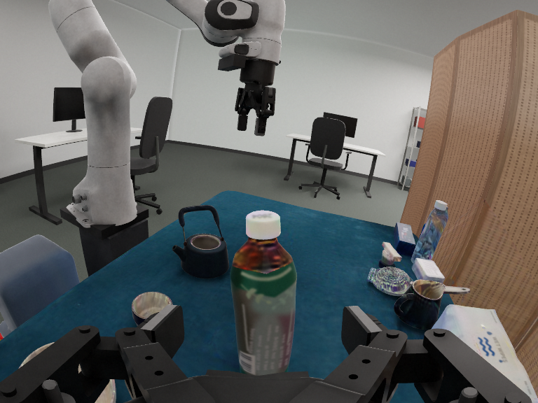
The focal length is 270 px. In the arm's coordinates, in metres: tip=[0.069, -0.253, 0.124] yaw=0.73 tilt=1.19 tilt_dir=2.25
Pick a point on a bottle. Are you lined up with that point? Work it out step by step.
Bottle: pixel (254, 319)
Where the gripper would land, going straight down: below the image
Error right in the image: about 0.000 m
Error up in the image: about 0.072 m
Image right, in the arm's axes = (cos(yaw), sin(yaw)) = (cos(0.73), sin(0.73)) = (0.745, 0.667)
Image up, in the arm's axes = (-sin(yaw), cos(yaw)) = (-0.667, 0.745)
Move = error right * image right + error up * image up = 0.000 * (0.745, 0.667) + 0.072 * (-0.667, 0.745) = (-0.048, 0.054) m
New position = tip + move = (0.069, -0.253) + (-0.048, 0.054) = (0.021, -0.199) m
Distance to move = sqrt((-0.048)^2 + 0.054^2) = 0.072 m
Lined up (within 0.02 m)? 0.072 >= 0.02, so no
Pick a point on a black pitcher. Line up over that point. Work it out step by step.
Black pitcher: pixel (425, 309)
Where the gripper would land, going straight down: below the image
Error right in the image: about 0.299 m
Error up in the image: about 0.194 m
Image right, in the arm's axes = (cos(yaw), sin(yaw)) = (cos(0.73), sin(0.73)) = (0.745, 0.667)
Image up, in the arm's axes = (-sin(yaw), cos(yaw)) = (-0.667, 0.745)
Move = error right * image right + error up * image up = 0.299 * (0.745, 0.667) + 0.194 * (-0.667, 0.745) = (0.093, 0.344) m
New position = tip + move = (0.069, -0.253) + (0.093, 0.344) = (0.162, 0.091) m
Distance to move = sqrt(0.093^2 + 0.344^2) = 0.356 m
Lined up before moving (within 0.02 m)? 0.356 >= 0.02, so no
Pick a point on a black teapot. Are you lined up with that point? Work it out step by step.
Black teapot: pixel (213, 253)
Where the gripper would land, going straight down: below the image
Error right in the image: about -0.078 m
Error up in the image: about 0.304 m
Image right, in the arm's axes = (cos(yaw), sin(yaw)) = (cos(0.73), sin(0.73)) = (0.745, 0.667)
Image up, in the arm's axes = (-sin(yaw), cos(yaw)) = (-0.667, 0.745)
Move = error right * image right + error up * image up = -0.078 * (0.745, 0.667) + 0.304 * (-0.667, 0.745) = (-0.261, 0.174) m
New position = tip + move = (0.069, -0.253) + (-0.261, 0.174) = (-0.192, -0.079) m
Distance to move = sqrt((-0.261)^2 + 0.174^2) = 0.314 m
Lined up (within 0.02 m)? 0.314 >= 0.02, so no
